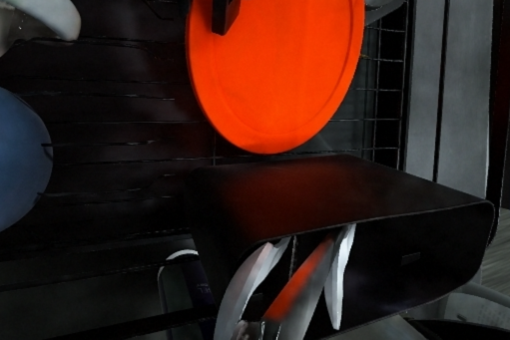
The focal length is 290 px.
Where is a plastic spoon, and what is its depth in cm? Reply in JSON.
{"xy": [249, 274], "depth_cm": 8.5}
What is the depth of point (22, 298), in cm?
22.4
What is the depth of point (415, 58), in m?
0.34
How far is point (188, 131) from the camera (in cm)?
23.8
